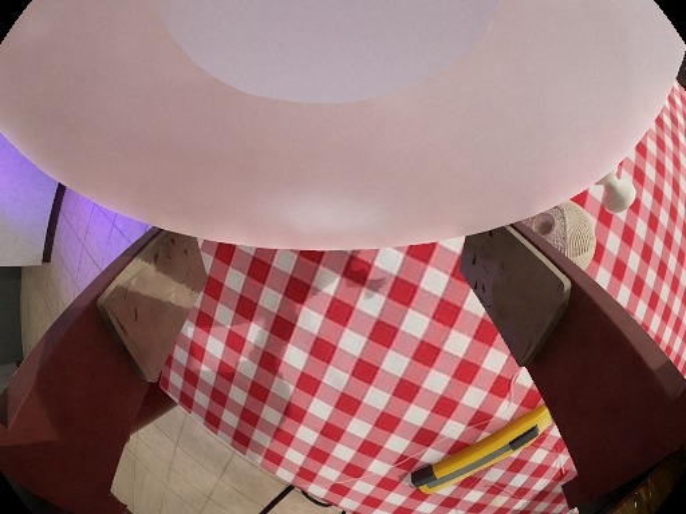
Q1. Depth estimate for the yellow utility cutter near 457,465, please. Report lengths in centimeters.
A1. 16.9

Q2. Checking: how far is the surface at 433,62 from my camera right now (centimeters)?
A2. 13.0

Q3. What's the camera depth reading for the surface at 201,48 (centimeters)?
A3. 12.5

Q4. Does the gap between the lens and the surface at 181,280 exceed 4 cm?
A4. Yep.

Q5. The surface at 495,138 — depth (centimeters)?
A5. 1.8

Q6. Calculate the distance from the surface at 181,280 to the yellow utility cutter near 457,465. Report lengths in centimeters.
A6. 23.8

